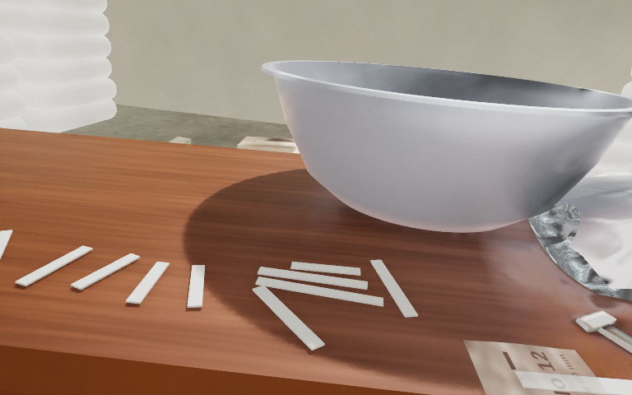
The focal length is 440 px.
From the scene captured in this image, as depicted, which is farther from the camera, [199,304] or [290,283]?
[290,283]

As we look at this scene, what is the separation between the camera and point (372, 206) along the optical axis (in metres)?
0.360

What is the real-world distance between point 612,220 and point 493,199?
0.103 meters

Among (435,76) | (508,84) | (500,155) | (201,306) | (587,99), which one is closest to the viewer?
(201,306)

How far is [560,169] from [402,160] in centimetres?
11.3

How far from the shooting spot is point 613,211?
1.148 ft

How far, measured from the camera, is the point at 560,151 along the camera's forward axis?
29.9 cm

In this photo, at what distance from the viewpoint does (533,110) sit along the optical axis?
0.868ft

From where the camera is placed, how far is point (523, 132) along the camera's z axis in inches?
11.16

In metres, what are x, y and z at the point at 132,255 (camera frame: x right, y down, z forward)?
(-0.123, 0.039, 0.293)

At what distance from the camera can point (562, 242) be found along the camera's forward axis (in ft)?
1.157

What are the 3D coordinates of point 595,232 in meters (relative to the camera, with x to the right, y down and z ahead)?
(0.213, 0.027, 0.336)

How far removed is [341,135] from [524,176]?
0.132 m

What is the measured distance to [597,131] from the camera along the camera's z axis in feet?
0.987

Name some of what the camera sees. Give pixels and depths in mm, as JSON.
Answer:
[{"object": "small pale block", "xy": [604, 323], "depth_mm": 260}, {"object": "white strip", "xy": [385, 277], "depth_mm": 292}]

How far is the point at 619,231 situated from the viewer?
0.329 metres

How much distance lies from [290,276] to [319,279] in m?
0.019
